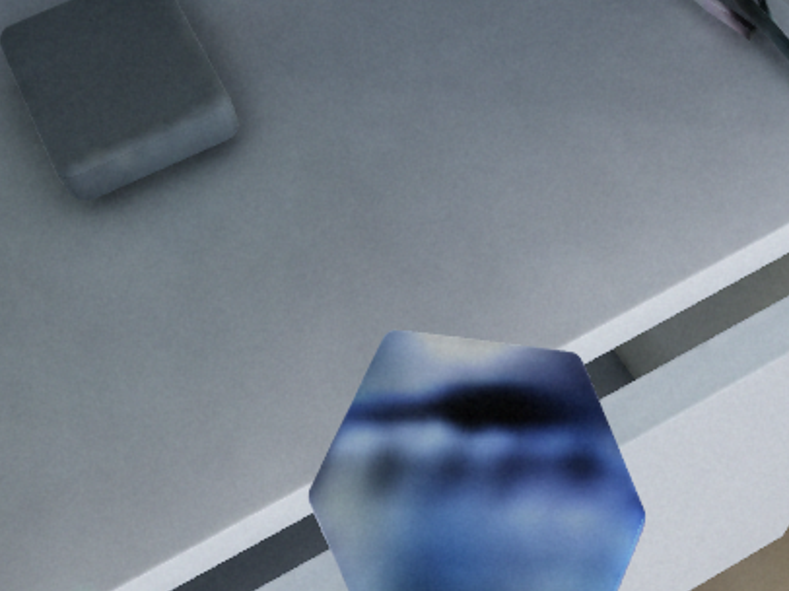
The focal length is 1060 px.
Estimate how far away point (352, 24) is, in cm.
35.7
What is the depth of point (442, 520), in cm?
17.6
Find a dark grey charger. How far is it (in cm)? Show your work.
Pixel: (119, 117)
Endpoints: (33, 120), (201, 46)
Apparent size = sqrt((201 - 33)**2 + (120 - 46)**2) = 184 px
Actual size ~ 5.7 cm
Distance = focal length * actual size / apparent size = 1060 * 5.7 / 184 = 32.8 cm
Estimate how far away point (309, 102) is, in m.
0.34
